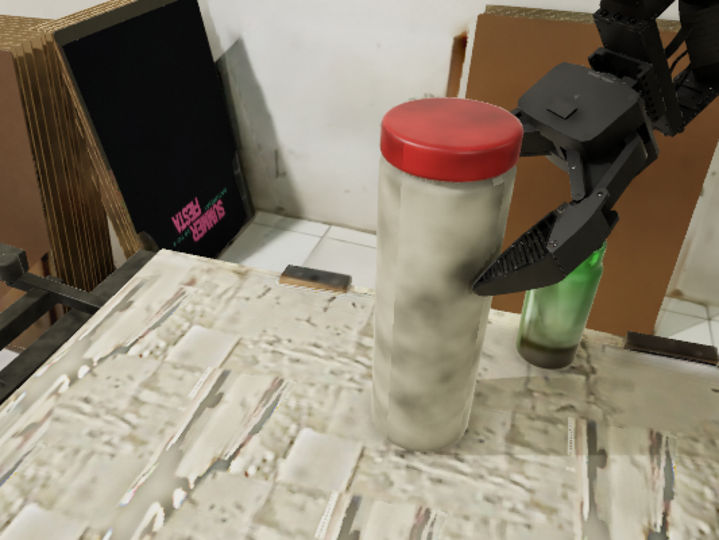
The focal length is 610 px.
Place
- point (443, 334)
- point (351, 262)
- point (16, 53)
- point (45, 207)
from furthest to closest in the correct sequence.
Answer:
point (351, 262)
point (45, 207)
point (16, 53)
point (443, 334)

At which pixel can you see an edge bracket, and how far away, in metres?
[304, 277], 0.686 metres

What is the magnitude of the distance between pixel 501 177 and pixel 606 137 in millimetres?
73

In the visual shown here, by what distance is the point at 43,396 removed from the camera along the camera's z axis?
54.3cm

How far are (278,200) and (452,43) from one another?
846 mm

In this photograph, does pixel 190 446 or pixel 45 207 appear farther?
pixel 45 207

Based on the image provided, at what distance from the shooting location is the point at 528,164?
5.355 ft

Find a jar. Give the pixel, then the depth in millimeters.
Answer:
(426, 164), 351 millimeters

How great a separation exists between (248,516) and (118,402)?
173 mm

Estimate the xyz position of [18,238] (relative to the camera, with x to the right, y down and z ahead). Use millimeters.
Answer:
(-854, -79, 1496)

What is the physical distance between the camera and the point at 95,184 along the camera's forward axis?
1.62 m

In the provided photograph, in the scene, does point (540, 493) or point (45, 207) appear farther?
point (45, 207)

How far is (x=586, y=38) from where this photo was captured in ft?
4.82

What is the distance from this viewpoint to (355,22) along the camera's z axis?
68.62 inches

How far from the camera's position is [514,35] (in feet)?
4.98

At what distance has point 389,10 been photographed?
1.69m

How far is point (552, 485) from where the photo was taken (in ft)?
1.57

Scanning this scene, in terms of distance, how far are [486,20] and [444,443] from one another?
1.31m

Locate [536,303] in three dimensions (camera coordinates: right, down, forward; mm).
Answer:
(159, 30, 553)
